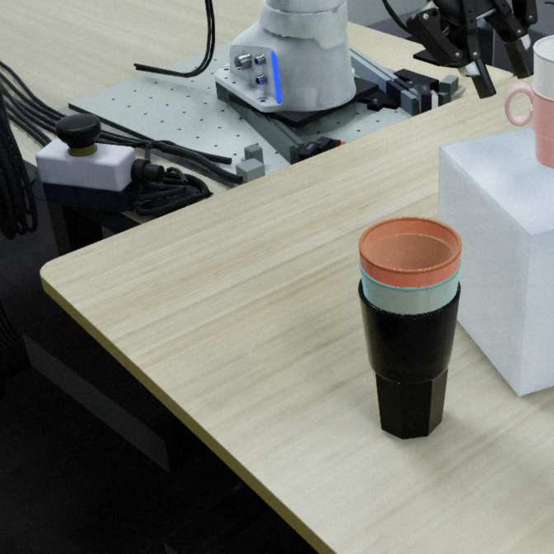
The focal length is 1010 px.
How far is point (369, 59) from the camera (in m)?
1.624
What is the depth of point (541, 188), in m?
0.823
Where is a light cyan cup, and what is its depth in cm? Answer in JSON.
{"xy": [401, 304], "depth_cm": 72.5}
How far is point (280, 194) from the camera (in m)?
1.145
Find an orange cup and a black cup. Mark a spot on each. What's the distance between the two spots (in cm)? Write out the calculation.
Orange cup: at (396, 252), depth ~ 78.0 cm
Black cup: at (393, 339), depth ~ 74.4 cm
Offset in the image plane ~ 6.3 cm
Depth offset = 78.0 - 74.4 = 3.6 cm
Total distance = sqrt(offset in the image plane**2 + depth offset**2) = sqrt(6.3**2 + 3.6**2) = 7.3 cm
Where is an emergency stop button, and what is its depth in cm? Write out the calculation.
Pixel: (64, 165)
Edge pixels: (50, 143), (132, 204)
Size in pixels = sqrt((132 - 50)**2 + (204 - 143)**2) = 102 px
True size ~ 13.0 cm
Distance from the camera = focal length * true size / size in pixels = 1010 * 13.0 / 102 = 128.7 cm
